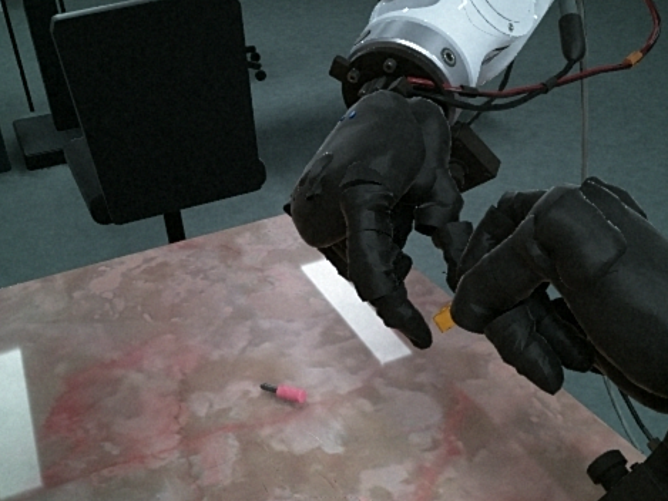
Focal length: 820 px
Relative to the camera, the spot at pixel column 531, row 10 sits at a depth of fifty-five centimetres.
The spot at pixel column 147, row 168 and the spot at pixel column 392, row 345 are one hundred twenty-three centimetres apart.
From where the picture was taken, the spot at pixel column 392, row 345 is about eighty-four centimetres away.
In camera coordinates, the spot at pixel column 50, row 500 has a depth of sixty-nine centimetres.
